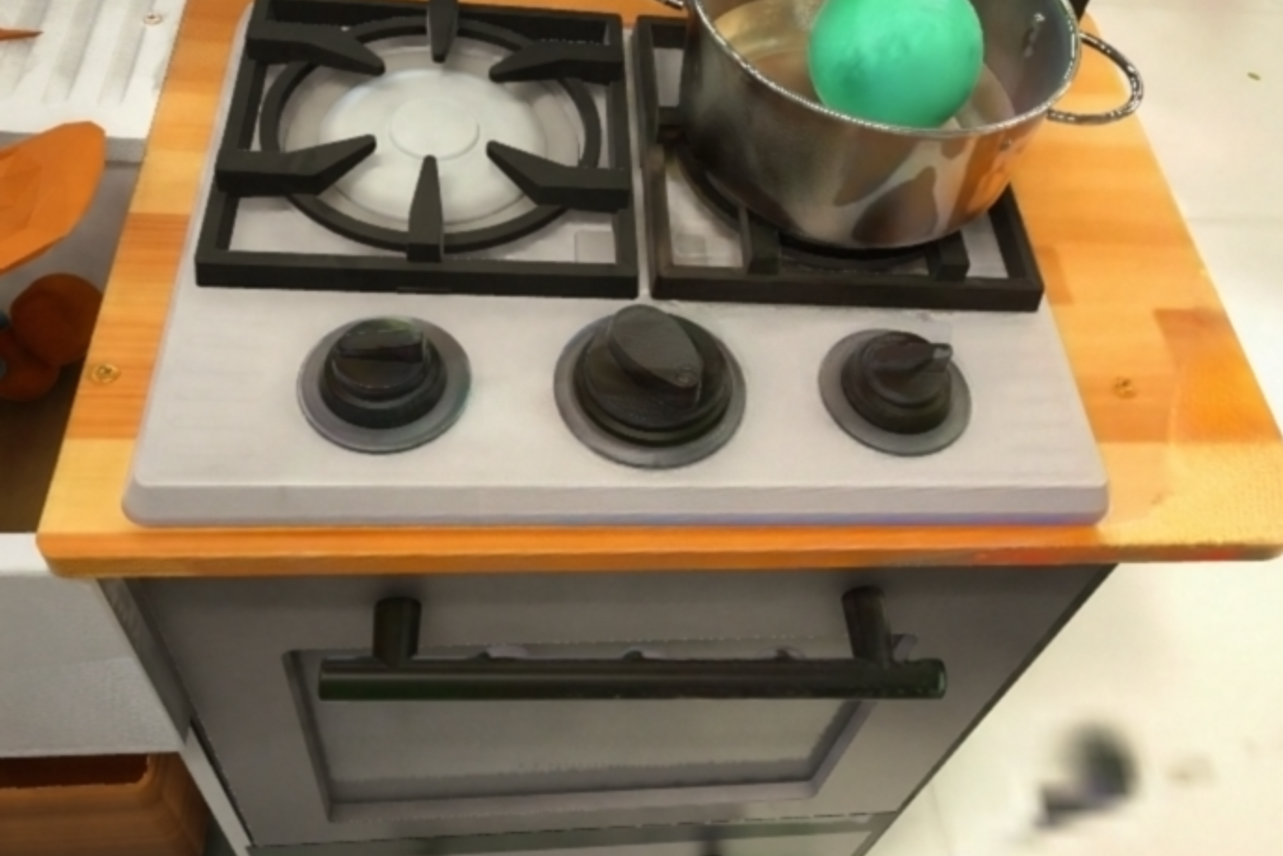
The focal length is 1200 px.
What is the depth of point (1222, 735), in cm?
97.5
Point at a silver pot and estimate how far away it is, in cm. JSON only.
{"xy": [765, 69], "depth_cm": 44.5}
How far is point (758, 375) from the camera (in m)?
0.384
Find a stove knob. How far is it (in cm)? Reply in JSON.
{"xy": [888, 370], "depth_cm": 37.1}
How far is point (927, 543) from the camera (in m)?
0.372
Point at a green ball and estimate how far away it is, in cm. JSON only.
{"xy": [903, 43], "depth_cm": 38.6}
